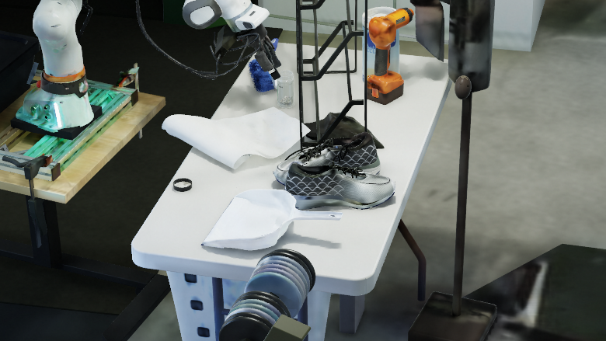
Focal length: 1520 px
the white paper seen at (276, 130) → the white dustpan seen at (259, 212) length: 0.40 m.
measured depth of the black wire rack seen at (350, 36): 3.89 m.
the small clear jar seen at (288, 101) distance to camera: 4.31 m.
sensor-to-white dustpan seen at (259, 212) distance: 3.83 m.
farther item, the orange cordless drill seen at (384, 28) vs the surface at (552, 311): The surface at (552, 311).
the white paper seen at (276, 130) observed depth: 4.17 m.
